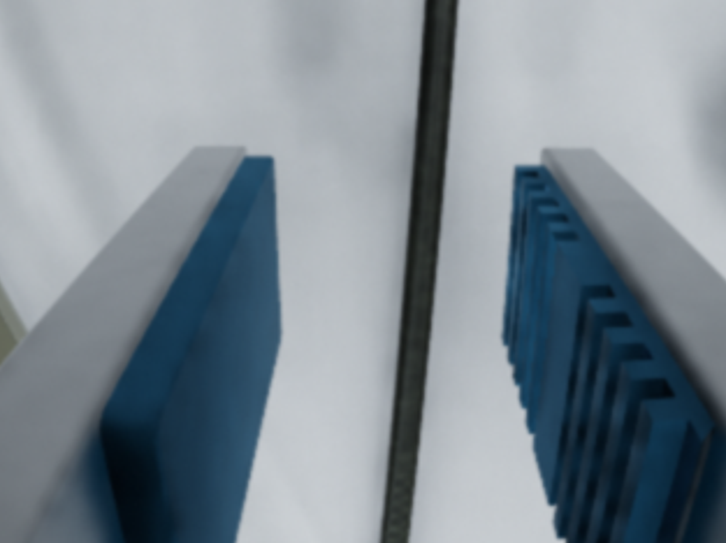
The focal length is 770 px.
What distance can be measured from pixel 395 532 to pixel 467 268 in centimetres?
5.3

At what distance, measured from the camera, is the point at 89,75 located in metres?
0.107

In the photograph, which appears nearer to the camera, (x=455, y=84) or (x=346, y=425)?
(x=455, y=84)

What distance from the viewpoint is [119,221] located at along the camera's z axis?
117 mm

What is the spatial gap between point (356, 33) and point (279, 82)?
13 millimetres

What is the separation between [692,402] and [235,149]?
5.3 centimetres

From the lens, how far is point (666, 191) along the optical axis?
113mm

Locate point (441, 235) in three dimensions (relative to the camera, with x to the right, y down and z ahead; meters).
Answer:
(0.012, -0.005, 0.117)

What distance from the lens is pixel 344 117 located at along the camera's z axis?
4.28 inches

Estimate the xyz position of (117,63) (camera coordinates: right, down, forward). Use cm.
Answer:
(-3.6, -3.0, 10.6)

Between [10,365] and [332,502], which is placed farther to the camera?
[332,502]

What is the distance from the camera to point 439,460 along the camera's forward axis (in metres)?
0.136

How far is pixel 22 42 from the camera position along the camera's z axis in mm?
104

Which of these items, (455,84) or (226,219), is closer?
(226,219)

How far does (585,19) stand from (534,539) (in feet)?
0.323

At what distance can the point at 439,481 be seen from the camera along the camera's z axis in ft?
0.453

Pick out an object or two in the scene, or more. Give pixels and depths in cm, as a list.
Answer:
- black chopstick (434, 156): 10.7 cm

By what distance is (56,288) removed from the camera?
122 millimetres
